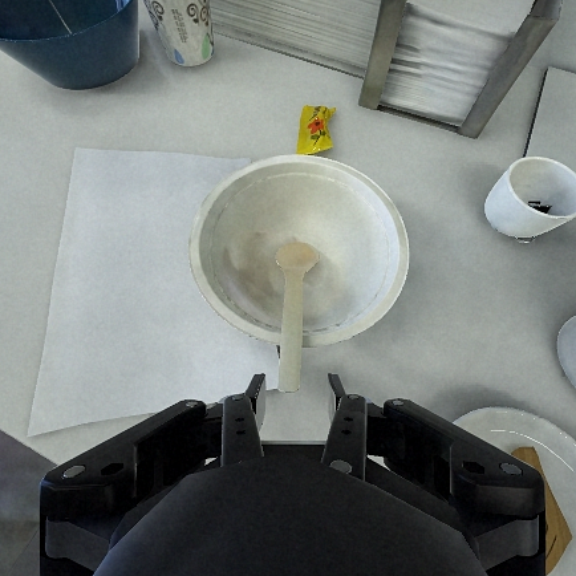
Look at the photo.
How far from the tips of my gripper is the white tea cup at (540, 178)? From the fingertips, the distance to the white tea cup at (540, 178) comes to 281 millimetres.
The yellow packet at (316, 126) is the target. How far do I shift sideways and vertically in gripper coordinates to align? The alignment correction needed for the yellow packet at (316, 126) in the end effector's frame is 20 millimetres right and 233 millimetres up.
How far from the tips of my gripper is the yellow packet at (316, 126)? From the fingertips, the distance to the yellow packet at (316, 126) comes to 269 millimetres.
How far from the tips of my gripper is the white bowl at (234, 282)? From the fingertips, the distance to the white bowl at (234, 282) comes to 97 millimetres.
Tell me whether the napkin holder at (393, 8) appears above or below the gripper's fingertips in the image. In the image, the napkin holder at (393, 8) is above the gripper's fingertips.
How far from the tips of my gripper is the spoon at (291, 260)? From the fingertips, the distance to the spoon at (291, 260) comes to 112 millimetres.
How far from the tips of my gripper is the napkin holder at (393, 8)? From the fingertips, the distance to the napkin holder at (393, 8) comes to 324 millimetres.
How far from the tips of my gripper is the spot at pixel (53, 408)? From the fingertips, the distance to the spot at pixel (53, 408) comes to 178 millimetres.
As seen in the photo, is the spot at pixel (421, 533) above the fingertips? No.
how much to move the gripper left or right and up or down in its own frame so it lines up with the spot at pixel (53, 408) The in-plane displacement from the gripper axis to the spot at pixel (53, 408) amounts to 174 millimetres left and 24 millimetres down.
